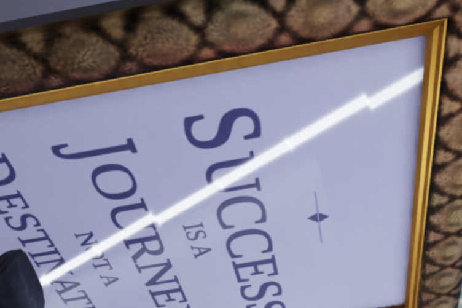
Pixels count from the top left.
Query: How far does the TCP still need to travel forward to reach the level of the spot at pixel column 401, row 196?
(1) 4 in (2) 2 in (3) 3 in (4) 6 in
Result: 3
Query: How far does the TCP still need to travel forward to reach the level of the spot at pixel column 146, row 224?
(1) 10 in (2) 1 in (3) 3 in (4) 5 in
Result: 3
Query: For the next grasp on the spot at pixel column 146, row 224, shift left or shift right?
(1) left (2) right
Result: 1
